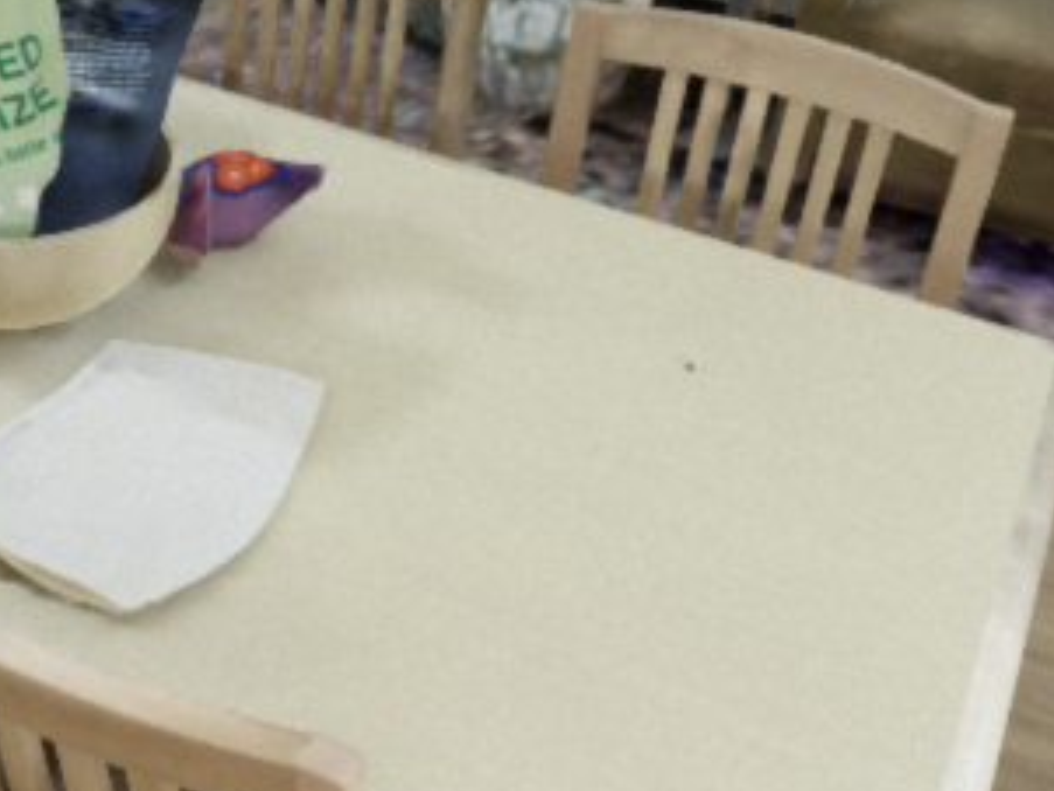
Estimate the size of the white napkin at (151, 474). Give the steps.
Real span: about 20.2 cm
Edges: (3, 425), (269, 514)
Span in the image = sqrt((269 - 3)^2 + (514 - 425)^2) = 280 px
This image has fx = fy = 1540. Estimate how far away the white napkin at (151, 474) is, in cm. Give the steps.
Distance from the camera = focal length * real span / span in the image = 1540 * 20.2 / 280 = 111.1 cm
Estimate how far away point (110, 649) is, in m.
0.973
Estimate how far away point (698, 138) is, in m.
1.696
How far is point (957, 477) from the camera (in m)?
1.178
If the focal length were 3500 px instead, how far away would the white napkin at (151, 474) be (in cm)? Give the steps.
Distance from the camera = focal length * real span / span in the image = 3500 * 20.2 / 280 = 252.5 cm
